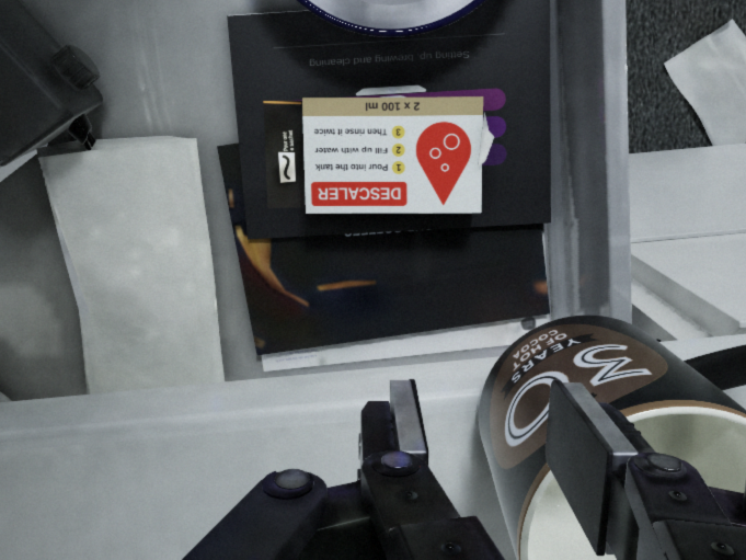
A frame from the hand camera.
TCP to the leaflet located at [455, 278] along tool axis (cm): 30.5
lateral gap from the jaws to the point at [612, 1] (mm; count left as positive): -112
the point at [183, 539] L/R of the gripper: left
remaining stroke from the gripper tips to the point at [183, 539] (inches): 4.7
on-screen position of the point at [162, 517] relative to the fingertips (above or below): below
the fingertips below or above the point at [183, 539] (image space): above
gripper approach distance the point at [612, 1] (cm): 24.0
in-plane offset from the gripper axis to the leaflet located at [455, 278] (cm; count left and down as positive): -3.8, 4.5
